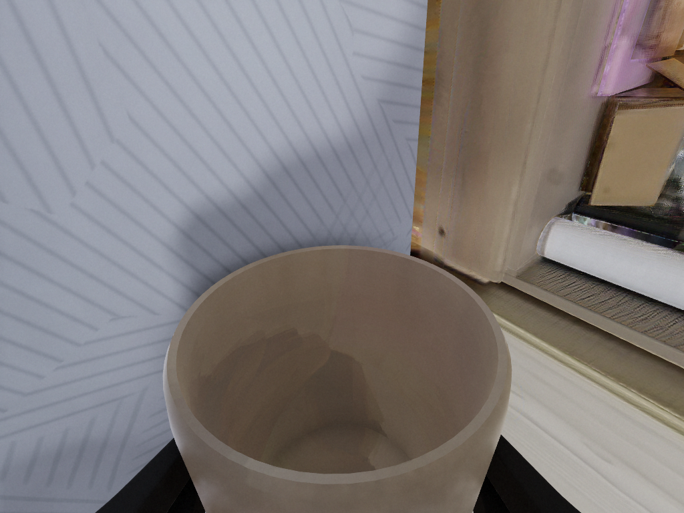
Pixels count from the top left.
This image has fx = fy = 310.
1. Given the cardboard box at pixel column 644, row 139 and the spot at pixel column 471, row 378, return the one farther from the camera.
The cardboard box at pixel column 644, row 139.
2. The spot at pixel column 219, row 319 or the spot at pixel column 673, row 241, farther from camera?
The spot at pixel column 673, row 241.
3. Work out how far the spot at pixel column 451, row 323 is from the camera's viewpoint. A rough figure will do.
0.09 m.
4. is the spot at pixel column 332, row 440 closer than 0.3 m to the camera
Yes.
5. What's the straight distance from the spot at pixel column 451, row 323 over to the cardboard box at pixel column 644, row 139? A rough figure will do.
0.43 m.
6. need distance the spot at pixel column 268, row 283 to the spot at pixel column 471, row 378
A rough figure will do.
0.06 m.
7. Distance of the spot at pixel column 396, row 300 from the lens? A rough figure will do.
0.11 m.
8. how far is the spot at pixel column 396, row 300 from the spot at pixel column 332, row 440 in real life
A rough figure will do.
0.08 m.
